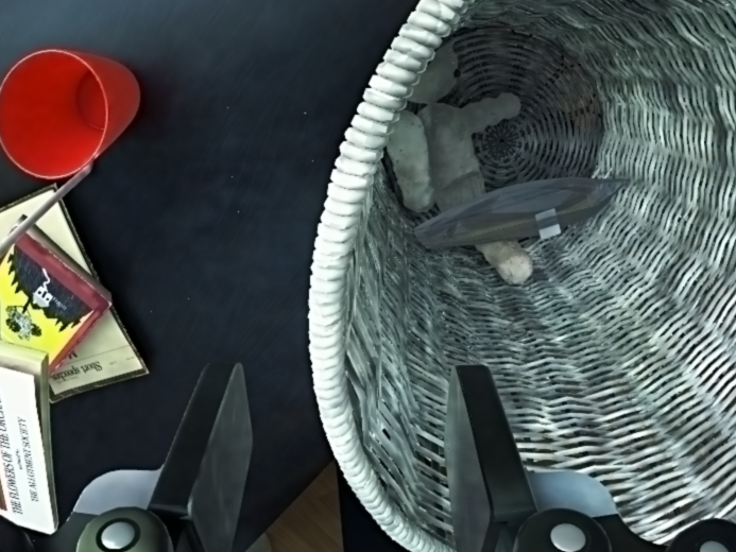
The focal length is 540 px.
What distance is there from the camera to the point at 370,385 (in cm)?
17.1

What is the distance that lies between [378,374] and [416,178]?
189 millimetres

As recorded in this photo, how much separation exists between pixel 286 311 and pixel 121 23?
26.3cm

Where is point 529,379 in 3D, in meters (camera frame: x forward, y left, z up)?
(0.305, -0.096, -0.061)

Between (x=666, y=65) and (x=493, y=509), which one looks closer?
(x=493, y=509)

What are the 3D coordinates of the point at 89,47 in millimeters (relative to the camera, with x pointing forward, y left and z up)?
(334, 202, 171)

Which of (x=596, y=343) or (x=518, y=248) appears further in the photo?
(x=518, y=248)

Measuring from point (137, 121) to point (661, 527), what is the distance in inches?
16.43

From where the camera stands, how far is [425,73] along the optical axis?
1.105 feet

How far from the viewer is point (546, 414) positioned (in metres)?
0.278

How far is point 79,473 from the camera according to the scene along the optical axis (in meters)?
0.490

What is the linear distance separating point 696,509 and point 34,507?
36.0 centimetres

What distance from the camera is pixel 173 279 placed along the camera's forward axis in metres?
0.416

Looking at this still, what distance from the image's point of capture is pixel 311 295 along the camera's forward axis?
0.128 meters

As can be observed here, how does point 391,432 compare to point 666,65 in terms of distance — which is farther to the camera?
point 666,65

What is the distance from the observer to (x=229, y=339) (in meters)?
0.444

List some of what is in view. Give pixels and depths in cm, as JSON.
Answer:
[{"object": "red cup", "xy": [88, 113], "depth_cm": 35.0}, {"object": "grey translucent packet", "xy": [536, 197], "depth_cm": 33.4}]

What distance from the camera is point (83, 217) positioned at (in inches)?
15.16
